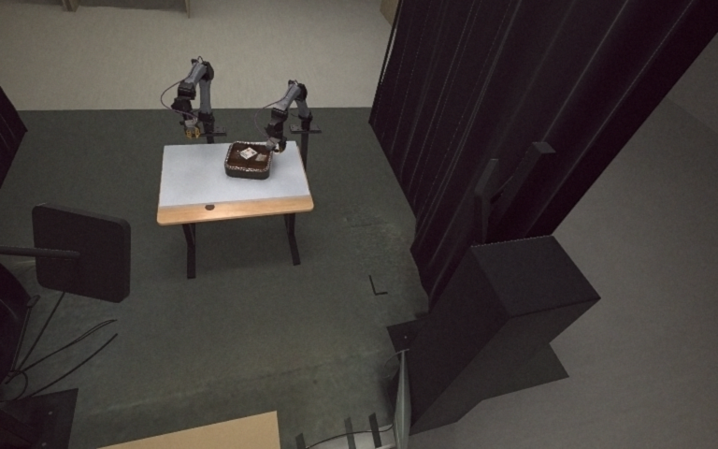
Q: Report the depth value at the spot at pixel [274, 176]. (Unit: meters) Round it.
A: 2.3
Q: For the spot at pixel [169, 120] and the spot at pixel [306, 413], which is farther from the camera?
A: spot at pixel [169, 120]
Q: How far does the spot at pixel [472, 328] lie from the point of view of this shot in meters? Round it.
A: 1.2
Q: Does the spot at pixel [456, 406] or the spot at pixel [150, 125] sit farther from the camera?
A: spot at pixel [150, 125]
Q: What's the 3D distance the spot at pixel [472, 328] to the spot at pixel [150, 125] in meters? Round it.
A: 3.2
Q: Estimate how far the spot at pixel [169, 120] lies from the spot at pixel [274, 176] in the physical scene. (Unit: meters) Round it.
A: 1.8
Q: What's the camera depth reading for the spot at pixel [452, 131] in meters? Round it.
A: 2.4
